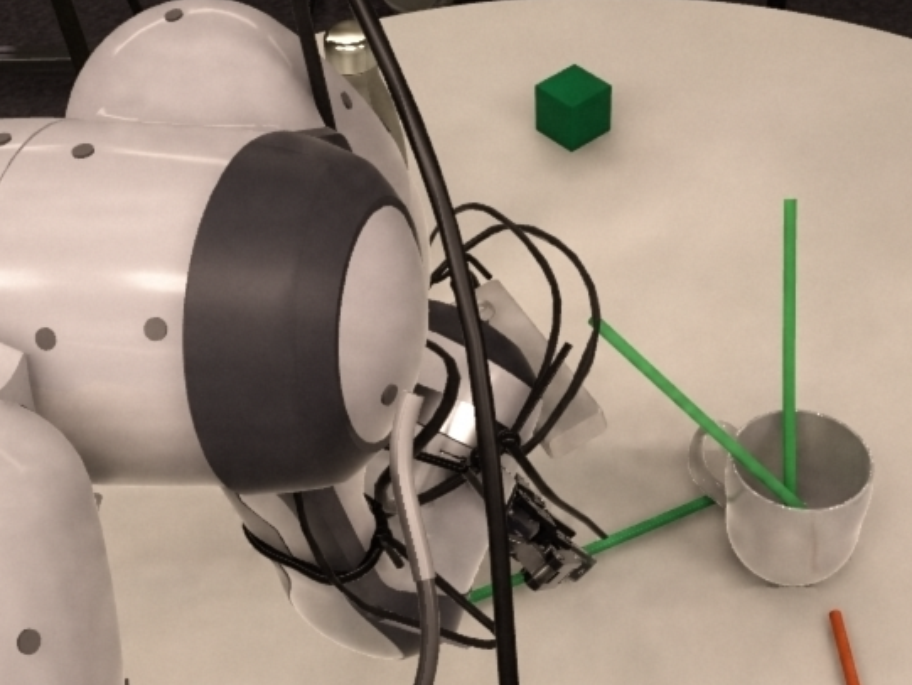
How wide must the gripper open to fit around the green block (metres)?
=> Around 0.07 meters
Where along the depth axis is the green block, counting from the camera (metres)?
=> Around 1.44 meters
